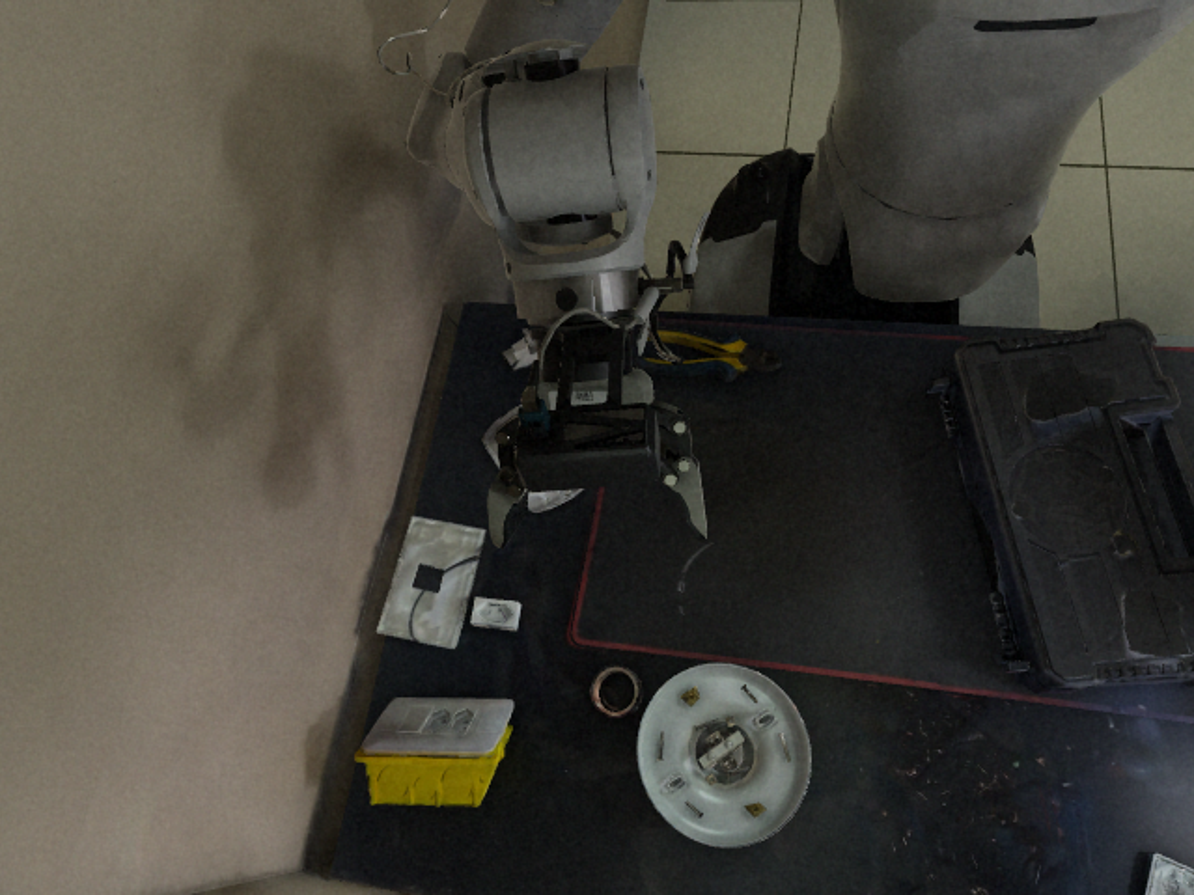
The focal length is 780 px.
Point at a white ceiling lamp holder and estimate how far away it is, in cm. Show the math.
Position in the image: (724, 698)
Opposite edges: (662, 817), (786, 693)
Span in pixels = √((786 − 662)² + (817 − 693)²) = 175 px
True span ≈ 14.1 cm
Depth = focal length × true span ÷ span in pixels = 780 × 14.1 ÷ 175 = 62.8 cm
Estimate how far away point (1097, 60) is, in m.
0.53
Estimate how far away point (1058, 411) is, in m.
0.68
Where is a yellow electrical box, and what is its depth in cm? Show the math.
Position in the image: (418, 731)
Opposite edges: (358, 749), (503, 753)
Span in pixels = √((503 − 358)² + (753 − 749)²) = 145 px
True span ≈ 12.1 cm
Depth = focal length × true span ÷ span in pixels = 780 × 12.1 ÷ 145 = 65.1 cm
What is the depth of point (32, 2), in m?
0.40
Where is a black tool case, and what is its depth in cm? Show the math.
Position in the image: (1053, 575)
Opposite edges: (1054, 334), (1145, 684)
Span in pixels = √((1145 − 1054)² + (684 − 334)²) = 362 px
True span ≈ 30.9 cm
Depth = focal length × true span ÷ span in pixels = 780 × 30.9 ÷ 362 = 66.6 cm
